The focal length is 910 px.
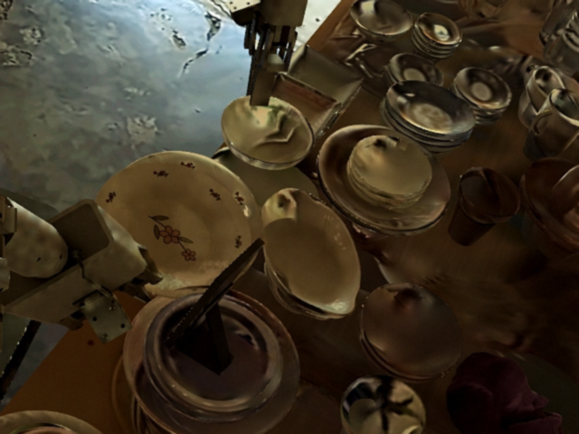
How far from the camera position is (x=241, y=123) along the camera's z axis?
111.0cm

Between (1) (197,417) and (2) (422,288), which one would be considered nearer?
(1) (197,417)

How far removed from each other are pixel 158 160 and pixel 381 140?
0.331m

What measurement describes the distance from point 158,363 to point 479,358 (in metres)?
0.440

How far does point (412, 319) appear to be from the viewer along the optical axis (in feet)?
3.776

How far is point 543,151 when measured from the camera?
4.835 feet

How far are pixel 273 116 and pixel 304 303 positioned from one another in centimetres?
23.6

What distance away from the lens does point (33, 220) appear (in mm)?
587

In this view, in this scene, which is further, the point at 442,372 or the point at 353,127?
the point at 353,127

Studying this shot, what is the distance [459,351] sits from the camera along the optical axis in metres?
1.111

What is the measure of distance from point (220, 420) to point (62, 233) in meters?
0.360

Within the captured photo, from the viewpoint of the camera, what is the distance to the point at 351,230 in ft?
4.156

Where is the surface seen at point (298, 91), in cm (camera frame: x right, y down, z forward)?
(1.4, -18.6, 135.3)

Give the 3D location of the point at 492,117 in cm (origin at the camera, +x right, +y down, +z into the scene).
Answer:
(32.7, -16.1, 146.8)

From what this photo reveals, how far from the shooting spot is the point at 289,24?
3.357 feet

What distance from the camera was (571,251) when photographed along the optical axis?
1332 mm

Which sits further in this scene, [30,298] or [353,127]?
[353,127]
